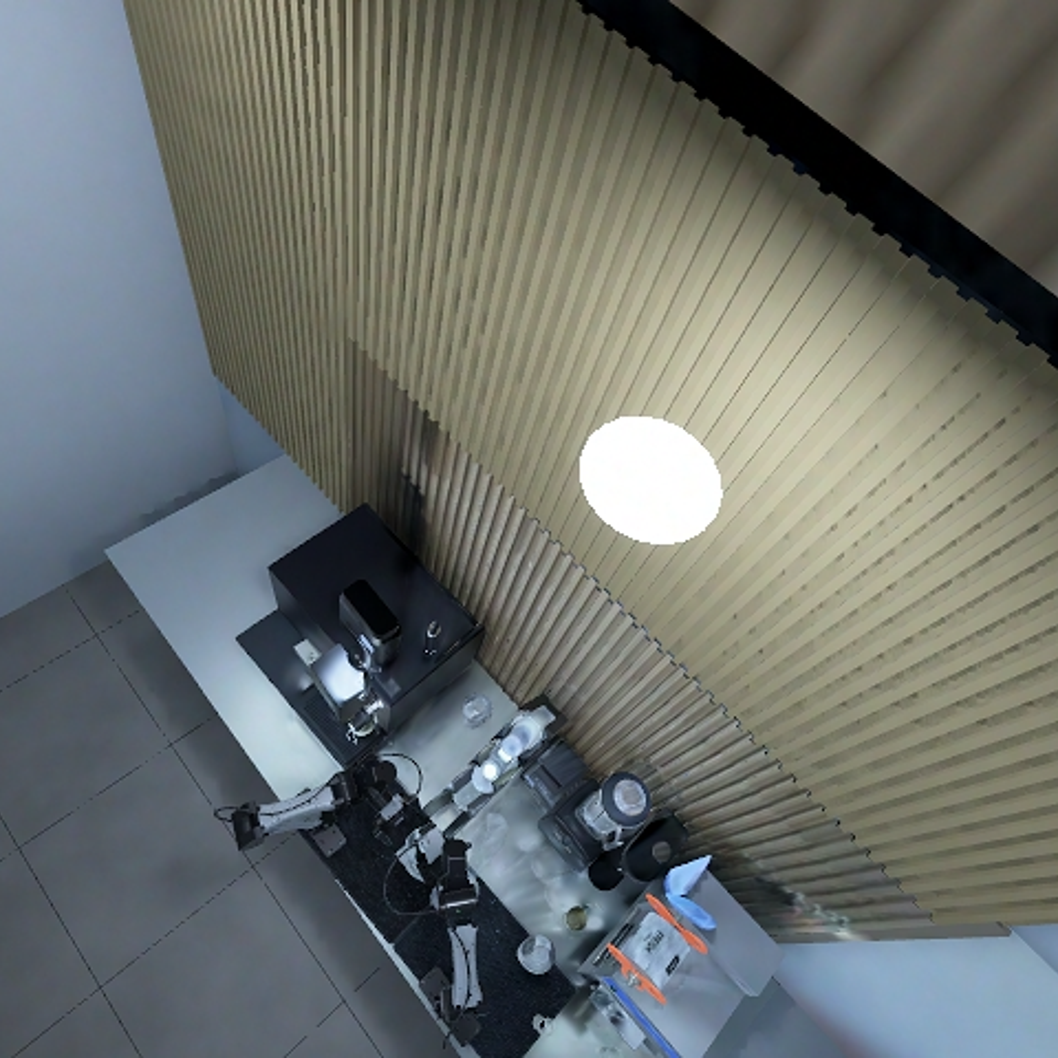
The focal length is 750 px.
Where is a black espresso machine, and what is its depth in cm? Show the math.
Pixel: (413, 589)
Opposite edges: (302, 542), (431, 697)
Size in pixels = √((431 - 302)² + (697 - 542)²) = 202 px
True size ≈ 62.3 cm
Depth = focal length × true size / size in pixels = 750 × 62.3 / 202 = 231.3 cm
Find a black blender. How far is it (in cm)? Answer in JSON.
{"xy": [565, 840], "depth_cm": 218.0}
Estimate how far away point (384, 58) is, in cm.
125.1
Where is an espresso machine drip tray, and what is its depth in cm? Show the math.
Pixel: (276, 657)
Opposite edges: (255, 624), (366, 753)
Size in pixels = √((366 - 255)² + (753 - 624)²) = 170 px
True size ≈ 55.6 cm
Depth = focal length × true size / size in pixels = 750 × 55.6 / 170 = 245.3 cm
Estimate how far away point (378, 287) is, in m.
1.68
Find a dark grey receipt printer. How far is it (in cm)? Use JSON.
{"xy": [567, 774], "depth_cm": 230.4}
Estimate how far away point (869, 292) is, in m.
0.87
